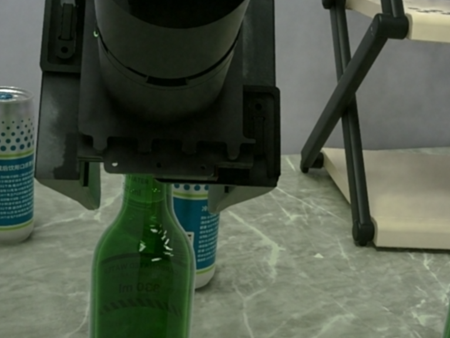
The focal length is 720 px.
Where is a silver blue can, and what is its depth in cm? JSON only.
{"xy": [10, 223], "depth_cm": 64.3}
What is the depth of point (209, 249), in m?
0.597
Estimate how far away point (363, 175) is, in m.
0.743
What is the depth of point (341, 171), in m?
0.860
